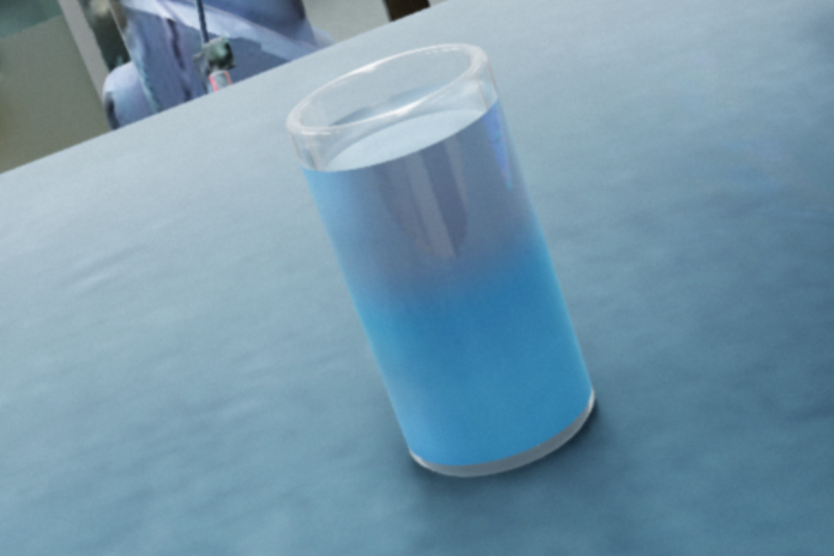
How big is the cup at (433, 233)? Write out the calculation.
True size ≈ 11.5 cm
Opposite edges: (376, 62), (512, 468)
Size in the image = √((512 - 376)² + (468 - 62)²) = 428 px
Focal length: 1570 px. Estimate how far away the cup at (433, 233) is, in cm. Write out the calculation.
Depth = focal length × true size / size in the image = 1570 × 11.5 / 428 = 42.2 cm
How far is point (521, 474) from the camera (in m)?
0.417
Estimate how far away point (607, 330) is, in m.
0.473
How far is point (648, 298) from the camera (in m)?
0.483
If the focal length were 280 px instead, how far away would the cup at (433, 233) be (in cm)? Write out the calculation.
Depth = focal length × true size / size in the image = 280 × 11.5 / 428 = 7.5 cm
